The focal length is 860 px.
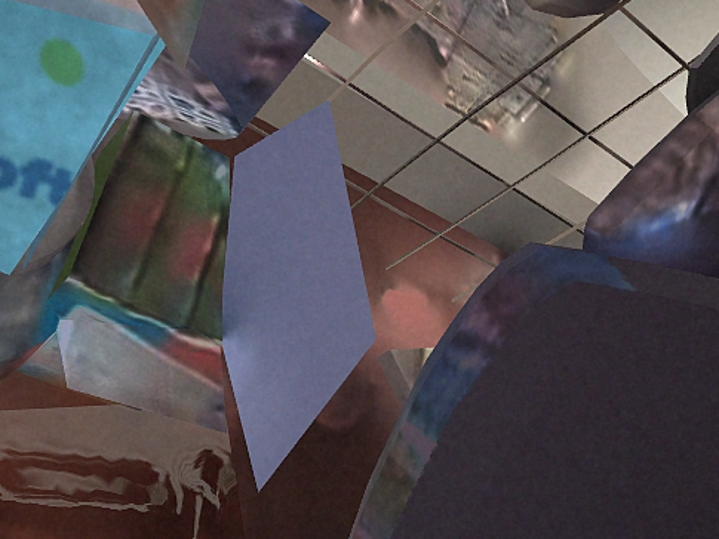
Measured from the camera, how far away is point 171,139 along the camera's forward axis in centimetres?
40.0

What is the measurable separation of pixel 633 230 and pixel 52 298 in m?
0.243

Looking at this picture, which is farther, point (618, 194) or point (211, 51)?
point (211, 51)

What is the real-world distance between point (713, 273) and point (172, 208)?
243 mm

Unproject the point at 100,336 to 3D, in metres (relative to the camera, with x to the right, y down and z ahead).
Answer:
(-0.109, 0.028, 0.362)

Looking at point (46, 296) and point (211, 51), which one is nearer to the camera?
point (46, 296)

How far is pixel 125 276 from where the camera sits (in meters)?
0.352

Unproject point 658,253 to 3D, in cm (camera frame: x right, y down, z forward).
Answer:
(6.9, -0.4, 19.9)

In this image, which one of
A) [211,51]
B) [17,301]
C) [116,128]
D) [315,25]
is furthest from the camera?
[116,128]

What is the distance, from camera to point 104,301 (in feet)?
1.142

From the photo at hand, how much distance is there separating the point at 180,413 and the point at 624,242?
234 millimetres

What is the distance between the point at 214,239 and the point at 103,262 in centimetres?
5.8

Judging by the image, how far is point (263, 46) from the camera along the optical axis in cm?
37.9

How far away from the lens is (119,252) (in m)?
0.355

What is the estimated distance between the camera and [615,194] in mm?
193

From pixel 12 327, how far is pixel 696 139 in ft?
0.865

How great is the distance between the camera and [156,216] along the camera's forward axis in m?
0.375

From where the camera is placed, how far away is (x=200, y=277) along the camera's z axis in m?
0.376

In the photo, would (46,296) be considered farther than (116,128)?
No

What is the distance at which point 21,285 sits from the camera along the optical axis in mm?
337

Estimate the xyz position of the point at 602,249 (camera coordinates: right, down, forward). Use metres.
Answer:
(0.055, -0.005, 0.196)

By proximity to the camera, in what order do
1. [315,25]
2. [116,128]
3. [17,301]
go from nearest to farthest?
[17,301] → [315,25] → [116,128]
